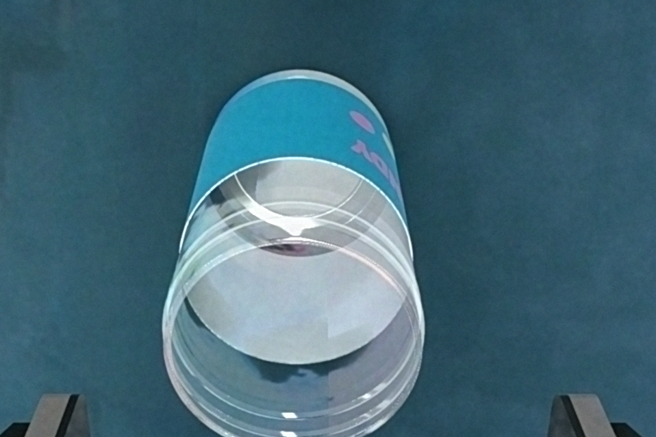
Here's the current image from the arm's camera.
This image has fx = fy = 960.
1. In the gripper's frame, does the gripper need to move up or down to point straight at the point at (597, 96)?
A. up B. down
A
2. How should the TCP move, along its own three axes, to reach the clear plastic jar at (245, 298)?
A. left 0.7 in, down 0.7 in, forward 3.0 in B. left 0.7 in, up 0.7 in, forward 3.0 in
A
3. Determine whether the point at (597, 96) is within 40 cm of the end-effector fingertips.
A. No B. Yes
B
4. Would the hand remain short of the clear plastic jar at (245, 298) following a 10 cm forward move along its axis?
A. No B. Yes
A
